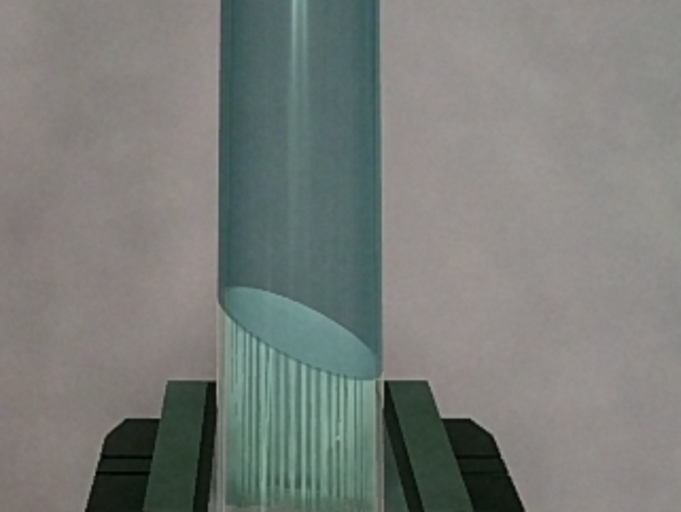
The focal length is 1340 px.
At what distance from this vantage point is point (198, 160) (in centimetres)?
21.8

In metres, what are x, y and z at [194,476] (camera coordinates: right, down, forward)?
(-0.015, 0.023, 0.141)

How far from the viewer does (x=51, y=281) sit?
0.702 ft

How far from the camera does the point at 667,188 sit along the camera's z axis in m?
0.222

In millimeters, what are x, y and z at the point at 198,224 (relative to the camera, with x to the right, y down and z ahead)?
(-23, -5, 217)

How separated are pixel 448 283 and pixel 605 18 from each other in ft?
0.167

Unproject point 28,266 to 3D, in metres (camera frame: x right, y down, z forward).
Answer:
(-0.050, 0.002, 0.214)

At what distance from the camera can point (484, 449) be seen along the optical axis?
0.158m

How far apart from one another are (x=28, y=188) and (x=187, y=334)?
0.035 meters

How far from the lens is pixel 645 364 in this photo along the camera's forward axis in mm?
218

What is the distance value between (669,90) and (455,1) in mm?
38

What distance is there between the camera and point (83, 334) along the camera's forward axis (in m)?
0.213

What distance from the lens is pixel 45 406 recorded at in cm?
21.1

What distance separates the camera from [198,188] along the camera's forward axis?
0.217 m

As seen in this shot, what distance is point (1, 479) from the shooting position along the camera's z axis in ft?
0.687
